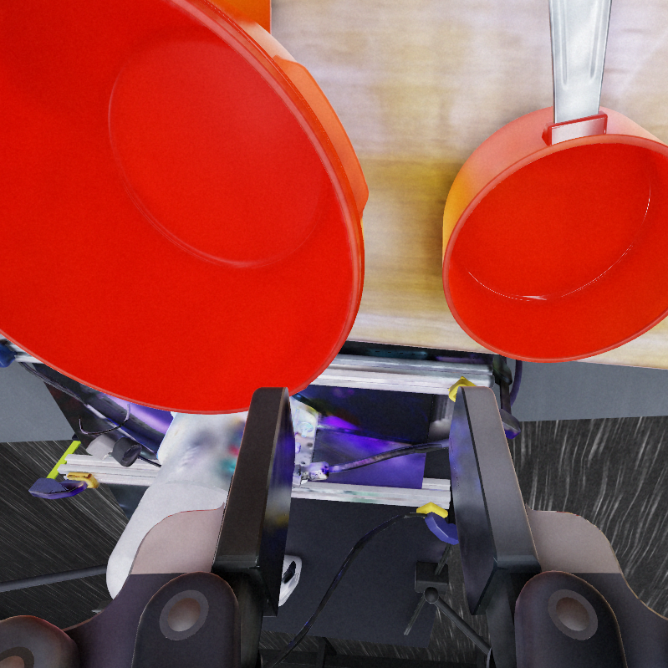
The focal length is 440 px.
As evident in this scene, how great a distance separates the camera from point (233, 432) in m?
0.46

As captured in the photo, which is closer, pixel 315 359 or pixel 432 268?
pixel 315 359

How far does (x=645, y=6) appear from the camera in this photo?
0.471ft

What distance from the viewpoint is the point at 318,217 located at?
20.3 cm

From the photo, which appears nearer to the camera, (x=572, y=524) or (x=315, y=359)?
(x=572, y=524)

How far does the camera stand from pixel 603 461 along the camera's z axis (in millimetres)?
1685

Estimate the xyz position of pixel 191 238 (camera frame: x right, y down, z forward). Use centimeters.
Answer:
(-6.7, -4.4, 22.2)

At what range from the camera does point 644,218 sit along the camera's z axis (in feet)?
0.59

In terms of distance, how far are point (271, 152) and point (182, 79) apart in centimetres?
3.9

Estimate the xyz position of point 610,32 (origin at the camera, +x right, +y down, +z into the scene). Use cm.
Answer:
(9.2, -9.9, 14.9)

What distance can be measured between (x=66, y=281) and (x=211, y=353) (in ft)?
0.20

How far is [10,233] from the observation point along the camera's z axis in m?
0.17

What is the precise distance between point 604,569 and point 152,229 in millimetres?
218

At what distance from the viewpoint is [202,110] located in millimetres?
185

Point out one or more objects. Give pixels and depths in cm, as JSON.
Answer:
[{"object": "red measuring cup", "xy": [563, 201], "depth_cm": 18.1}]

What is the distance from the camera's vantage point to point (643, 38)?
148mm

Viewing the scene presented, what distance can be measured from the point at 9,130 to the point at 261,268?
101mm

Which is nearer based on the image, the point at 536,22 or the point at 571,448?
the point at 536,22
